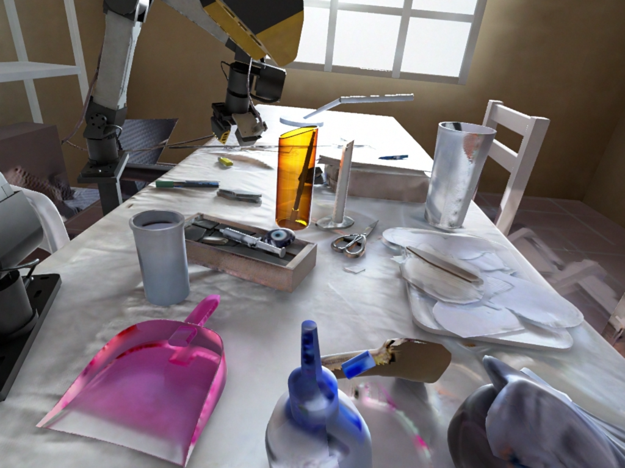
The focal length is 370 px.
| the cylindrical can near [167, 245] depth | 438 mm |
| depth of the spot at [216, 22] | 346 mm |
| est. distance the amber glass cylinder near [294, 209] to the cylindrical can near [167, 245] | 275 mm |
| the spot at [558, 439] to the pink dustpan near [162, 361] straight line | 356 mm |
